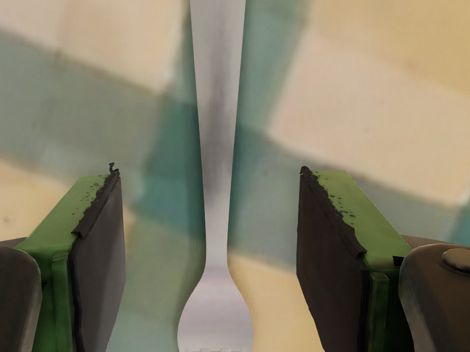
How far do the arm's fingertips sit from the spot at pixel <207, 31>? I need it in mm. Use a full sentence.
The gap from the gripper tips to the spot at pixel <207, 31> is around 44 mm.
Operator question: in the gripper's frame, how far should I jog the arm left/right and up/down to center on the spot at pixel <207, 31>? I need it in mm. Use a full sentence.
The in-plane displacement from the gripper axis to the spot at pixel <207, 31> amounts to 1 mm left and 36 mm up.
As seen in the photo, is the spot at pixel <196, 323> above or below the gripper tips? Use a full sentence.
In the photo, the spot at pixel <196, 323> is below the gripper tips.
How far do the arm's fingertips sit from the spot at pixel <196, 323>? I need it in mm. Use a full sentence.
The gap from the gripper tips to the spot at pixel <196, 323> is around 53 mm.
